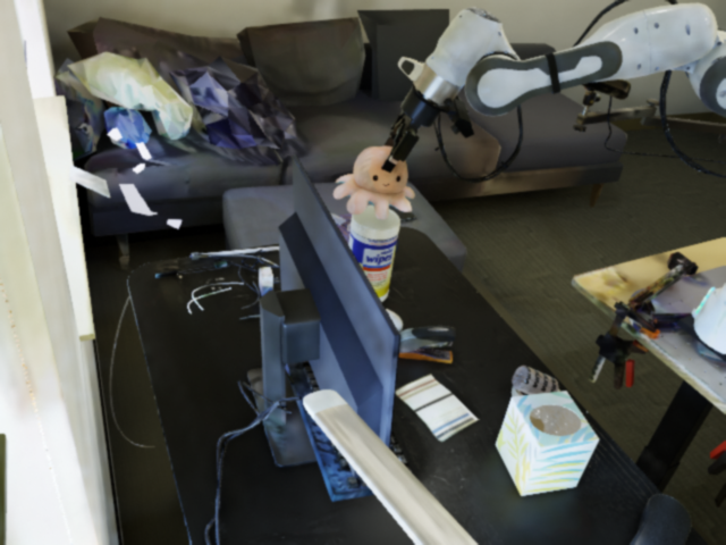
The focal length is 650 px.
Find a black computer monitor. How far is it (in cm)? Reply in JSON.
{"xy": [345, 351], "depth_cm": 96.9}
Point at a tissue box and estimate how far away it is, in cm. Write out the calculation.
Location: (541, 429)
Endpoints: (539, 394), (555, 490)
Apparent size = √((555 - 539)² + (490 - 394)²) = 97 px
Real size ≈ 16.8 cm
Distance from the camera = focal length · real size / apparent size = 650 · 16.8 / 97 = 112.6 cm
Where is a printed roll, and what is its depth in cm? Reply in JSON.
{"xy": [538, 383], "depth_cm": 126.9}
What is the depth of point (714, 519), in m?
2.00
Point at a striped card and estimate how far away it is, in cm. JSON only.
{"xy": [431, 393], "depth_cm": 128.9}
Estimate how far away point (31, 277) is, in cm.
60.1
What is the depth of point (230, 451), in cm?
113.0
